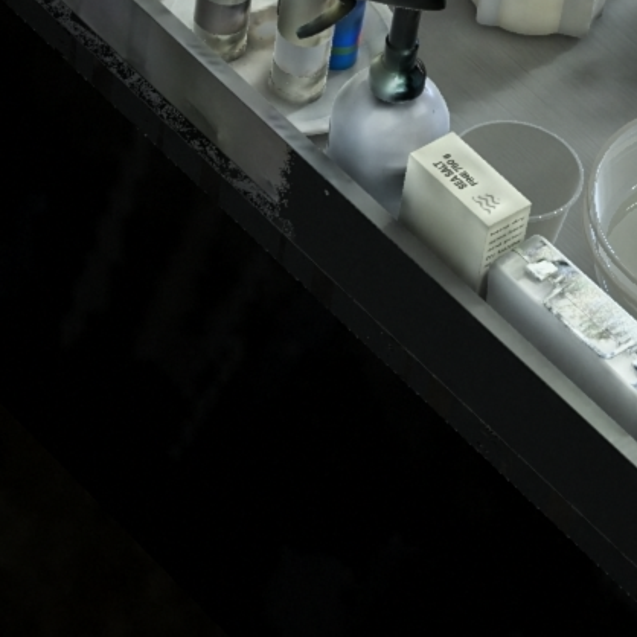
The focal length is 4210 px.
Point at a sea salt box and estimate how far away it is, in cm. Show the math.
Location: (447, 198)
Opposite edges: (408, 161), (508, 252)
Span in the image = √((508 − 408)² + (252 − 161)²) = 135 px
Actual span ≈ 11.1 cm
Distance = focal length × actual span / span in the image = 4210 × 11.1 / 135 = 346.2 cm
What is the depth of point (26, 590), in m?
4.456
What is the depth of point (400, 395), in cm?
385.9
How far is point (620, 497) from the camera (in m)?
3.377
